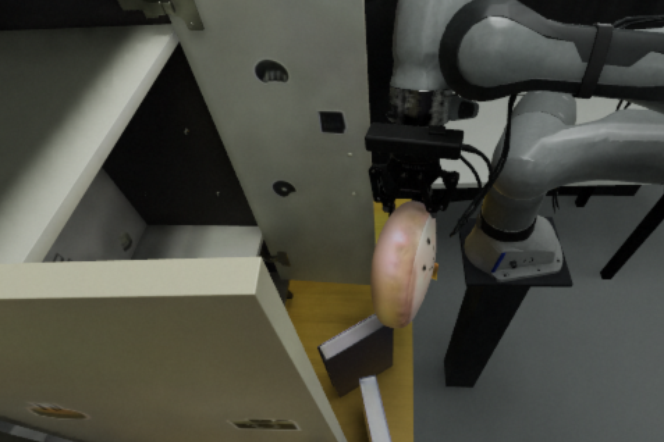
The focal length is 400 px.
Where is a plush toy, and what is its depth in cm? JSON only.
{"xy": [404, 270], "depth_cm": 58.3}
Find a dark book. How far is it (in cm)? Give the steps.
Pixel: (351, 346)
Edge pixels: (327, 373), (393, 334)
Size in pixels = sqrt((393 - 327)**2 + (373 - 334)**2) = 77 px
Physical size ~ 16.7 cm
Depth = focal length * physical size / size in pixels = 400 * 16.7 / 77 = 86.8 cm
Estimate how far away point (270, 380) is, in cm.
20.5
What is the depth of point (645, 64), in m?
0.383
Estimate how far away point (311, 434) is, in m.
0.319
